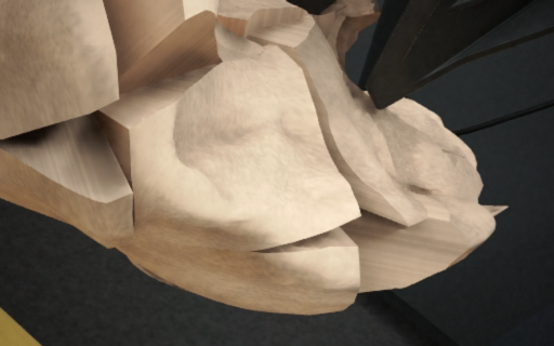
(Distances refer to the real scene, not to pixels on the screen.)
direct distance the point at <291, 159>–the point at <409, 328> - 2.03 meters
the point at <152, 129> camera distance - 0.48 meters
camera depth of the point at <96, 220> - 0.49 meters
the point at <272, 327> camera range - 2.49 meters
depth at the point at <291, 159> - 0.53 meters
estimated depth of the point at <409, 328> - 2.54 meters
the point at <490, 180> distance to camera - 2.31 meters
